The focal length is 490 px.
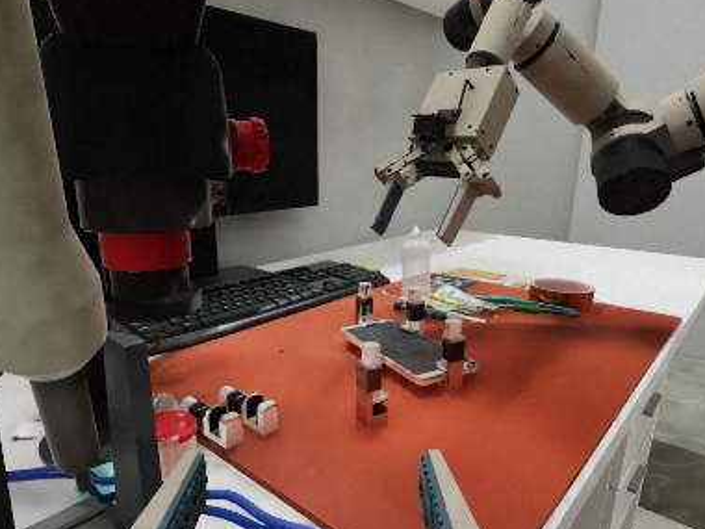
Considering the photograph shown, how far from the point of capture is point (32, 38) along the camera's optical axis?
0.14 metres

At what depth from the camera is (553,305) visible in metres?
0.70

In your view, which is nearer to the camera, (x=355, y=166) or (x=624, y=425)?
(x=624, y=425)

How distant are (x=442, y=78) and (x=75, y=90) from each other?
0.38 m

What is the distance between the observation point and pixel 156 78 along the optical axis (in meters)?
0.27

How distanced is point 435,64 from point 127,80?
124.3cm

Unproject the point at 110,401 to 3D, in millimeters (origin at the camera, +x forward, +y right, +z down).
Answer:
(233, -119, 68)

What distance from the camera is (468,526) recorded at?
5.22 inches

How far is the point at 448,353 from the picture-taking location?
45.0cm

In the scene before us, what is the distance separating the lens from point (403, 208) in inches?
53.84

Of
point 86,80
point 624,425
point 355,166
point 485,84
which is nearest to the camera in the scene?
point 86,80

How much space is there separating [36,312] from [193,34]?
0.18 metres

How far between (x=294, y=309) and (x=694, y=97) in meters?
0.55

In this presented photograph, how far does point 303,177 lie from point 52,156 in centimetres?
82.6

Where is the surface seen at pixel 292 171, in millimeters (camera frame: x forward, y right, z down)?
(946, -115, -173)

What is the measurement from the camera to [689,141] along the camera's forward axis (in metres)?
0.57

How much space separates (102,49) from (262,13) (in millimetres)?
745

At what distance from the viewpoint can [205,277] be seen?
0.85 m

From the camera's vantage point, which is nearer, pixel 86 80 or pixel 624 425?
pixel 86 80

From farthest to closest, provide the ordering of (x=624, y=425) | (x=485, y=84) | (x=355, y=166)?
(x=355, y=166) > (x=485, y=84) > (x=624, y=425)

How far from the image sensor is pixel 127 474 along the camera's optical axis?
237mm

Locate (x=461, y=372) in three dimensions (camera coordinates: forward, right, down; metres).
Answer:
(0.458, 0.102, 0.103)

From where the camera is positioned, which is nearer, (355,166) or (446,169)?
(446,169)
